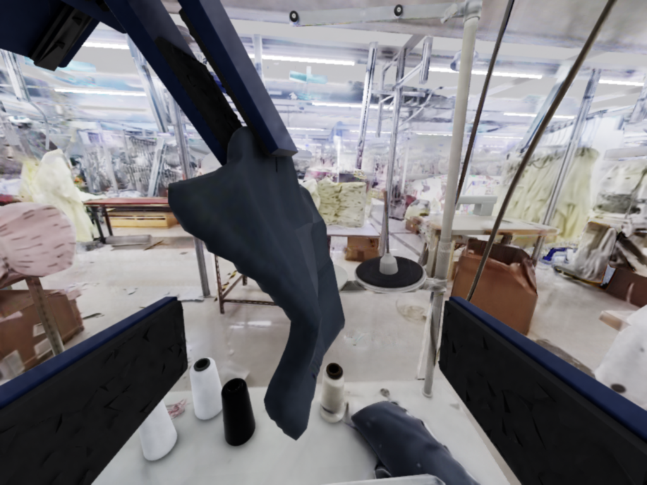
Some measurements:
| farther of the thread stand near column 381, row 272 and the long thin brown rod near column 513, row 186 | The thread stand |
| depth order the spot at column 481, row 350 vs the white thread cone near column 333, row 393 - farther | The white thread cone near column 333, row 393 |
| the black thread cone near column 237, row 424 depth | 393 mm |
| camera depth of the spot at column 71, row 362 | 45 mm |
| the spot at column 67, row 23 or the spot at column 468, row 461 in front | The spot at column 67, row 23 |
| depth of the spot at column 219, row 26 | 78 mm |
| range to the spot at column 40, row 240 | 933 mm |
